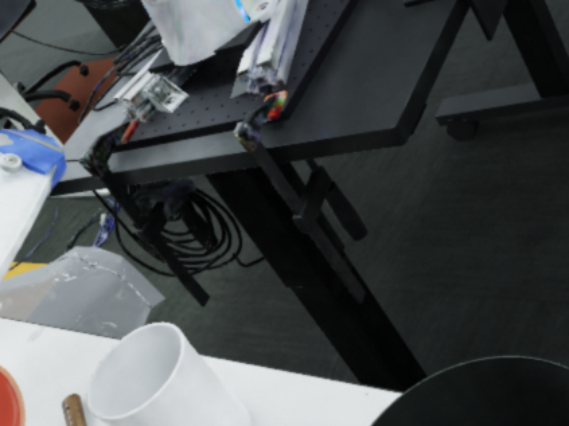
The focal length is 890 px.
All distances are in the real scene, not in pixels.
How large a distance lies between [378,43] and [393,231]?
1092mm

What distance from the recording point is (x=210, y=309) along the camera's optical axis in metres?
2.24

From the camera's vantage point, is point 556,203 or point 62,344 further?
point 556,203

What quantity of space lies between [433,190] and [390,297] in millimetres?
326

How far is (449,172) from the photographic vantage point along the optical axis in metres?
2.13

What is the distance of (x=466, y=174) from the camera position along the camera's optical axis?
2.09 meters

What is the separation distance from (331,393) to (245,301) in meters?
1.64

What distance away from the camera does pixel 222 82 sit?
1.14m

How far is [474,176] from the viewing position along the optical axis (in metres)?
2.07

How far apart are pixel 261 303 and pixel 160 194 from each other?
992 mm

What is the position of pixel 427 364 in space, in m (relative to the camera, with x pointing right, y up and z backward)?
(0.276, -0.295, -1.736)

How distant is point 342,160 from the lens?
240.9 cm

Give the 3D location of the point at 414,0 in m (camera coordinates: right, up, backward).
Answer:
(0.151, 0.246, -1.039)

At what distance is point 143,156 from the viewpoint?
1.13m

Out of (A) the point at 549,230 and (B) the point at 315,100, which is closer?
(B) the point at 315,100

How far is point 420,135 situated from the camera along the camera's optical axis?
7.557 feet

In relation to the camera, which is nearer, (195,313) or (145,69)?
(145,69)
